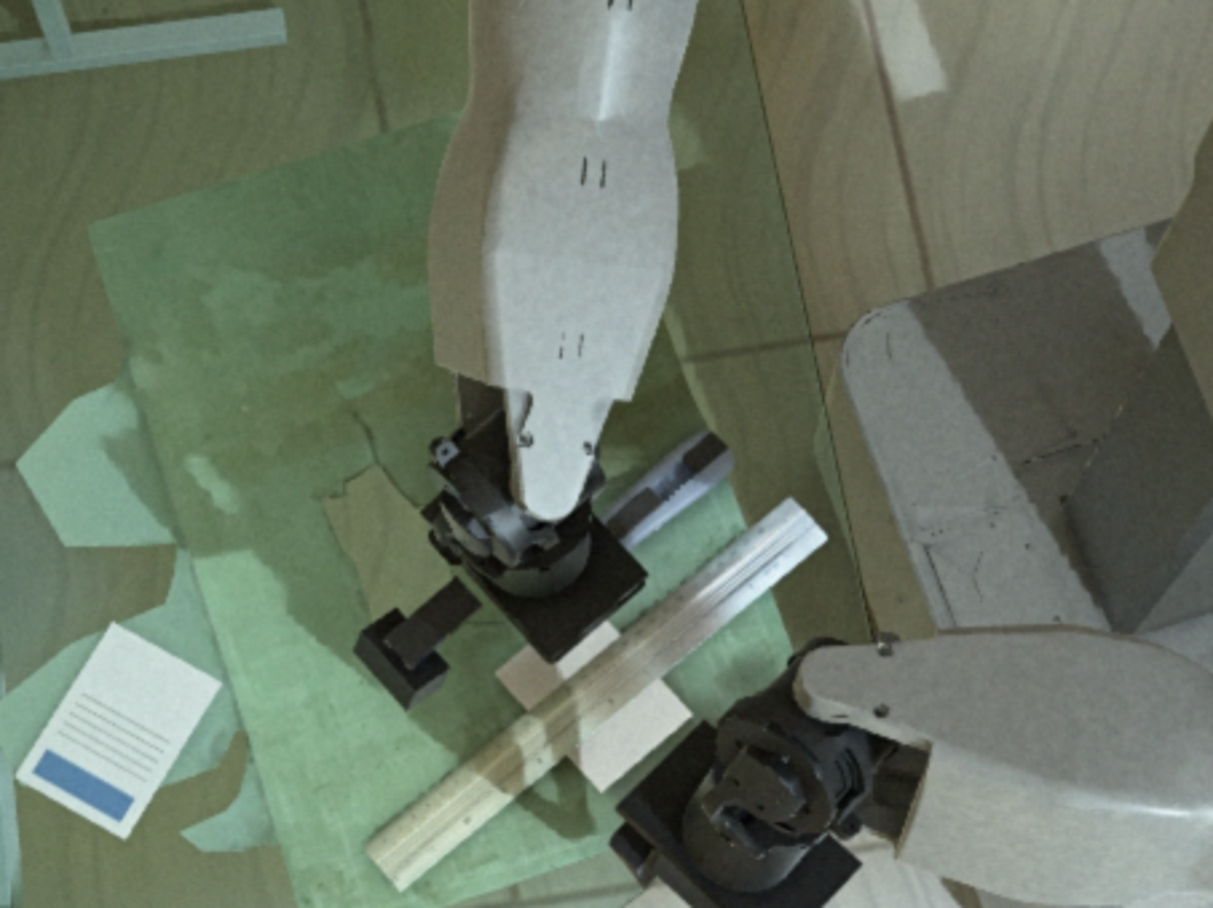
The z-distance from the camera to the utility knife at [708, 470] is 4.6 ft.
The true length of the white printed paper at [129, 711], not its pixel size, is 0.3 ft.
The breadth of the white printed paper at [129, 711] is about 0.2 ft.
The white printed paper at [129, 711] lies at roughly 4.6 ft from the camera.
